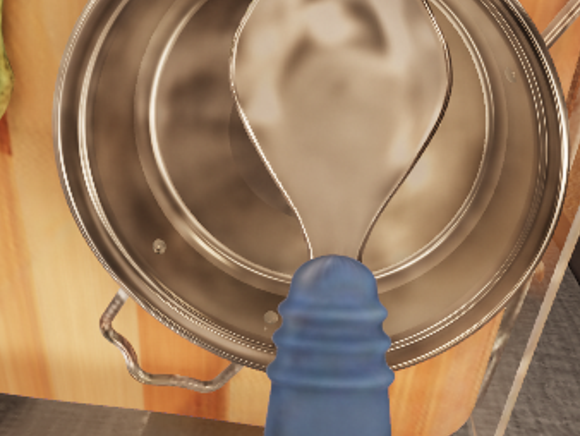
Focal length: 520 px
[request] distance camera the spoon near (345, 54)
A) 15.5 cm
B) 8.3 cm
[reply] B
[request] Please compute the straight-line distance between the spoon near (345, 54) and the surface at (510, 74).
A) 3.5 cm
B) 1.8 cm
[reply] A
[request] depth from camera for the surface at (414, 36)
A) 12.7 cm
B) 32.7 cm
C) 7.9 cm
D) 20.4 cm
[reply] C
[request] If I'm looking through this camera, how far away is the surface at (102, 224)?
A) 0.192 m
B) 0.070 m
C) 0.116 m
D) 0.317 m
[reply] C
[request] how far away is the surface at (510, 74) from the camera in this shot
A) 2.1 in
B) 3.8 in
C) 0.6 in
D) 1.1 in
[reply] B
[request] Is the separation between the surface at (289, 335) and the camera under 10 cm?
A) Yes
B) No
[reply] A
